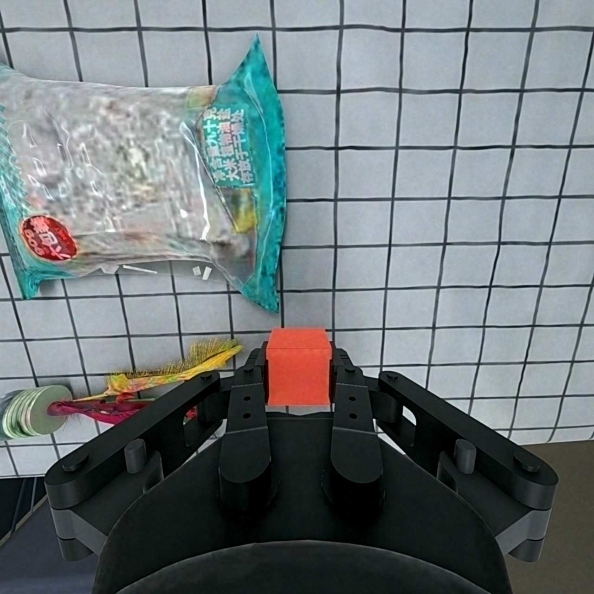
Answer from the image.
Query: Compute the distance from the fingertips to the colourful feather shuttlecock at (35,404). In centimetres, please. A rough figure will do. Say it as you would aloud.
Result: Twenty-two centimetres.
